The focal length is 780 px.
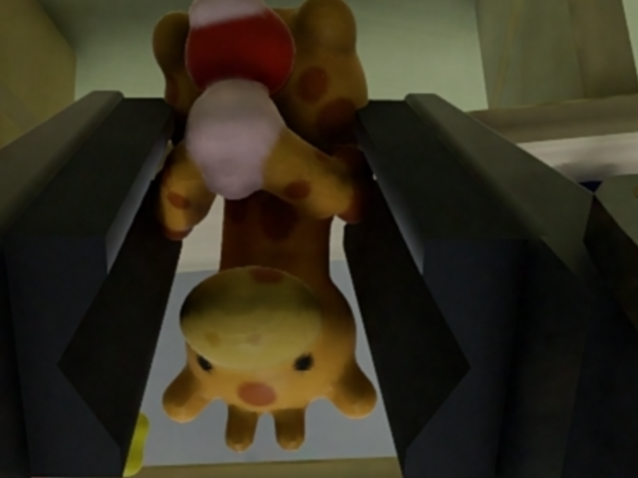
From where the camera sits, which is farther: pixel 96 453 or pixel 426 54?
pixel 426 54

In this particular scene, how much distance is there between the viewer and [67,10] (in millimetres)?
241

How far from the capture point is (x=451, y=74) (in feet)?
0.96

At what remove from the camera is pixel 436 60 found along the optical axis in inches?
11.14

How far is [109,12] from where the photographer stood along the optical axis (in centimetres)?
24.4

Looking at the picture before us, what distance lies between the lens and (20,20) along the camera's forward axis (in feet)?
0.73

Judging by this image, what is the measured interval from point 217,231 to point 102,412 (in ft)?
0.31

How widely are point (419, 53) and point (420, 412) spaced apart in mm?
228

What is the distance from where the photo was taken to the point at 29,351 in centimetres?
5.9

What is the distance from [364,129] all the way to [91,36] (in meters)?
0.19

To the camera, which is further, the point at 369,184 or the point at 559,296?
the point at 369,184

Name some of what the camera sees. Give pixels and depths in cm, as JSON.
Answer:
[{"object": "spotted animal figurine", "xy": [227, 88], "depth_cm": 8.6}]

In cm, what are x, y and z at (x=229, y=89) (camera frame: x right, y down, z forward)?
(-1.0, -1.6, 8.6)

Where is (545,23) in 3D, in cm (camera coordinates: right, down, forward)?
(4.4, -4.2, 15.7)

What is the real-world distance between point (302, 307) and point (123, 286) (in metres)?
0.02

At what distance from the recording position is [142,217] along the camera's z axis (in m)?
0.10

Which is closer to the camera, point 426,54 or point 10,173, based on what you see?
point 10,173

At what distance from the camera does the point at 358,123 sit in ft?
0.32
